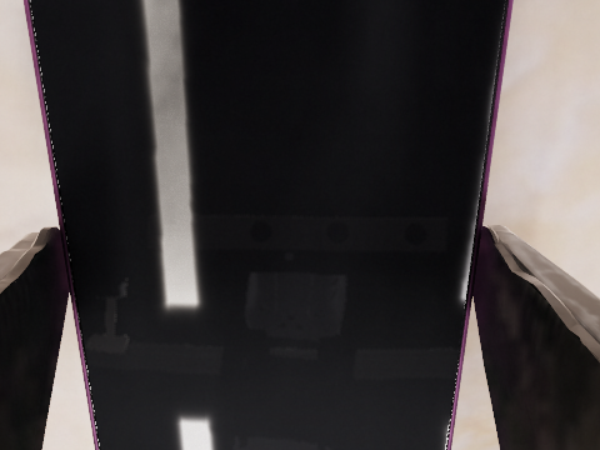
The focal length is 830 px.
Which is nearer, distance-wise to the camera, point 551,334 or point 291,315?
point 551,334

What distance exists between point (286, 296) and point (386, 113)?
0.125 feet

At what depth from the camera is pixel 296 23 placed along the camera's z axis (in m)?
0.121

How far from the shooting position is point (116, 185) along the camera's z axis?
13.5 centimetres

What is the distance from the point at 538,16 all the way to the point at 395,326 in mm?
63

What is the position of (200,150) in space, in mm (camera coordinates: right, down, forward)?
(-16, -12, 131)

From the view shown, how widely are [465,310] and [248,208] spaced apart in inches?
1.71

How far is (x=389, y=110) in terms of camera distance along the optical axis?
0.128 meters

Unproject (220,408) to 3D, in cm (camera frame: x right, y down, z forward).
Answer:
(-1.5, 3.5, 15.9)

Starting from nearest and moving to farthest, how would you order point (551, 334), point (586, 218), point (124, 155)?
point (551, 334) → point (124, 155) → point (586, 218)

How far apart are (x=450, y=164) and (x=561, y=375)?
0.136 ft

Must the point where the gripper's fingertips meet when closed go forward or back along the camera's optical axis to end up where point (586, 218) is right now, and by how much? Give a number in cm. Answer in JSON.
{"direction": "forward", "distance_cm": 3.6}

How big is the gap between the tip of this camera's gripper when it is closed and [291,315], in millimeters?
19

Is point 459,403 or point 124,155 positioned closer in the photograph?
point 124,155

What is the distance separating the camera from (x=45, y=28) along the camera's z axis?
0.399 feet

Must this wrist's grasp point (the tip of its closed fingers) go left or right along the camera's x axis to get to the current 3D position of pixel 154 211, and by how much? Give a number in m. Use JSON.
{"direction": "left", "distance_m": 0.019}

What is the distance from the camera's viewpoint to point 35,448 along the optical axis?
0.130 meters

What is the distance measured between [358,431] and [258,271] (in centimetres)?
4.2

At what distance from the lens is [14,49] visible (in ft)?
0.487

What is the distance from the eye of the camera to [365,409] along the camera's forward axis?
0.159 meters

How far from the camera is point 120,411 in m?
0.159

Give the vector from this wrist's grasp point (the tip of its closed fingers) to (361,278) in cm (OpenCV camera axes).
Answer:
(1.5, 1.1, 0.3)

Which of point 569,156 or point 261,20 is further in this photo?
point 569,156

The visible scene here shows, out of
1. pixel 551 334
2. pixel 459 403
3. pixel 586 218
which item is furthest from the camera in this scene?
pixel 459 403

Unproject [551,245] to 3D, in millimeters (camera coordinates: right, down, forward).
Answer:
(55, 5, 179)

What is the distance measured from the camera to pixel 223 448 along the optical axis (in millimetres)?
164
